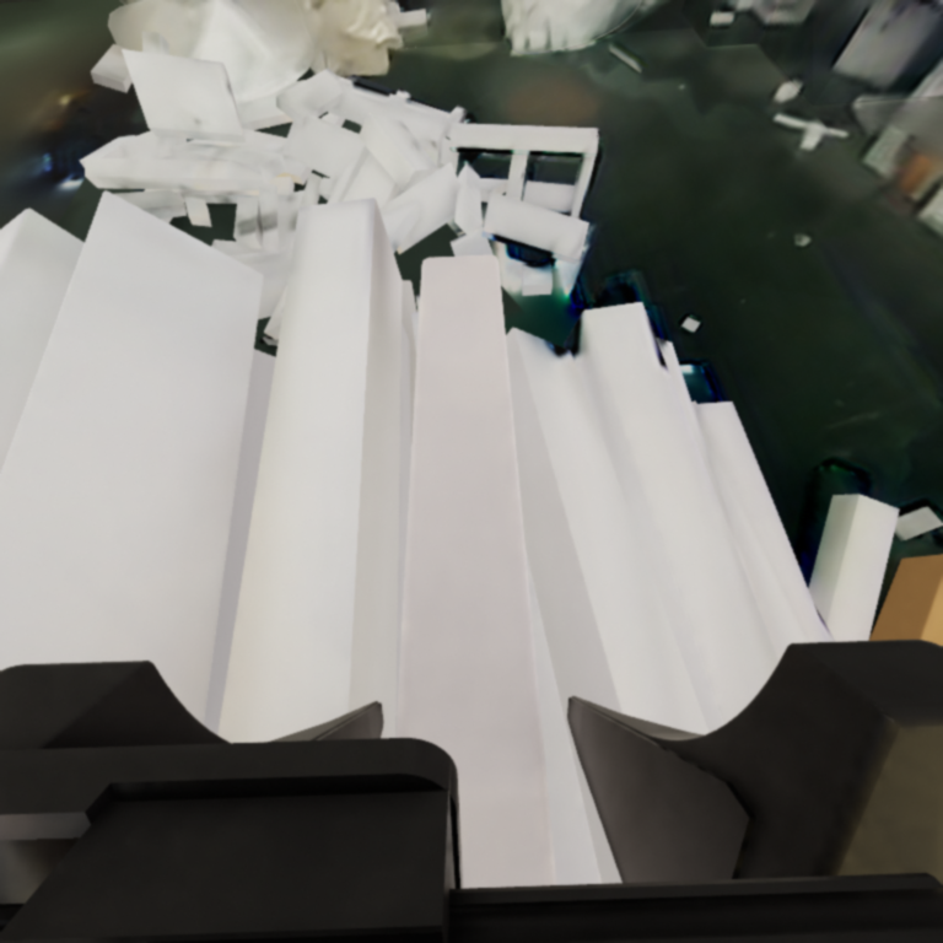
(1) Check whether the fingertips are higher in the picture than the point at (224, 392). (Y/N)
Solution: N.
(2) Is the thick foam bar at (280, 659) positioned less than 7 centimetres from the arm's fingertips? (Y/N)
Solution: N.
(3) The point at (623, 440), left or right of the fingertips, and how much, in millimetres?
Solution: Roughly 126 millimetres right for the point at (623, 440).
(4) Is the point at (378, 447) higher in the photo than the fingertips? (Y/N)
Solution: Y.
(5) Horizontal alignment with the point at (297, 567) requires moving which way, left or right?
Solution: That's left.
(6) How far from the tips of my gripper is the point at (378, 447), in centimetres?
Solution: Approximately 14.5 centimetres.
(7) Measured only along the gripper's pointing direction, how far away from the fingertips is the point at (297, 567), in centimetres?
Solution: Roughly 4.3 centimetres.
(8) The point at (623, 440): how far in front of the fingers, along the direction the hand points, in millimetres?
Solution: 168 millimetres ahead.
